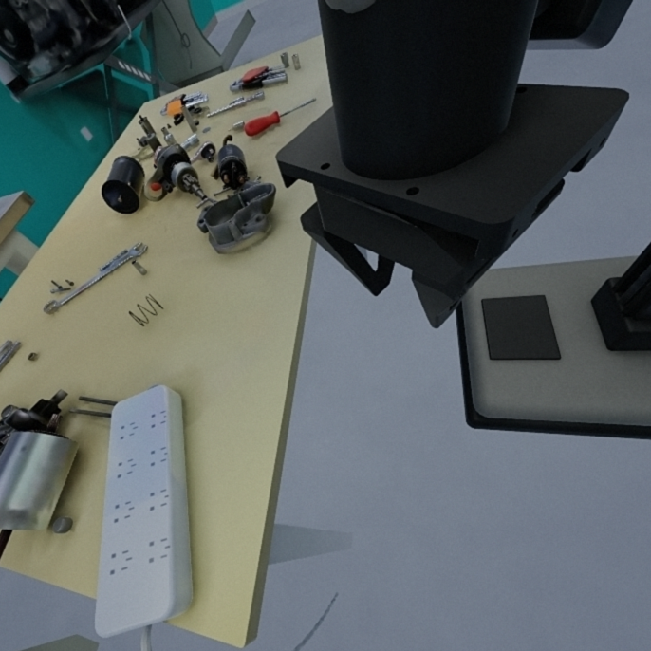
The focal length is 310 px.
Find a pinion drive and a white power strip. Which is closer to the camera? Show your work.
Pinion drive: pixel (177, 159), depth ≈ 57.6 cm
White power strip: pixel (148, 520), depth ≈ 26.9 cm
Comparison: 26.9 < 57.6
Closer to the camera: white power strip
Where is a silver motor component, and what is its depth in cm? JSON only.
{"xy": [31, 485], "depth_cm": 30.5}
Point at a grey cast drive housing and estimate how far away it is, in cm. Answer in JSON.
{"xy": [241, 219], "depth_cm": 44.3}
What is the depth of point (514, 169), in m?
0.09
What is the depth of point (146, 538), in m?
0.26
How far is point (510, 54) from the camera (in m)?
0.08
